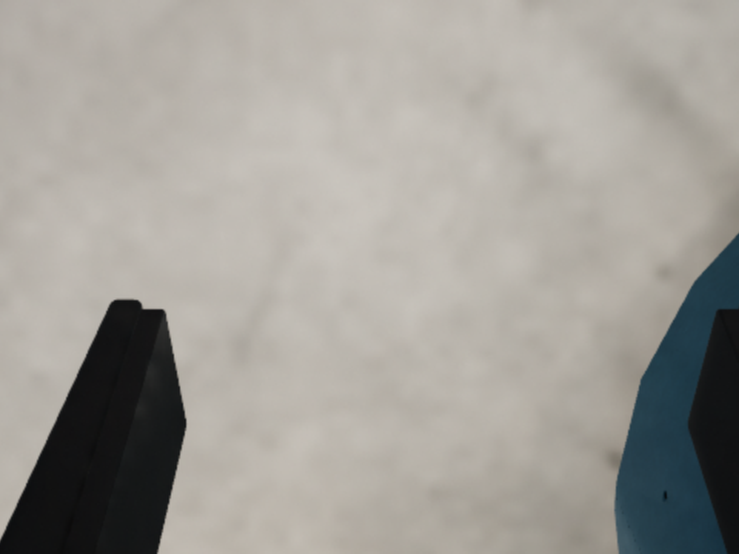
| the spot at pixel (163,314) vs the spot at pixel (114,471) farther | the spot at pixel (163,314) |
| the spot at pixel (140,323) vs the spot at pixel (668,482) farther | the spot at pixel (668,482) |
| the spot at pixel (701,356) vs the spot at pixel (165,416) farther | the spot at pixel (701,356) |
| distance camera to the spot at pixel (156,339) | 12.6 cm |
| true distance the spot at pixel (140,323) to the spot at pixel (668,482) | 46.8 cm |
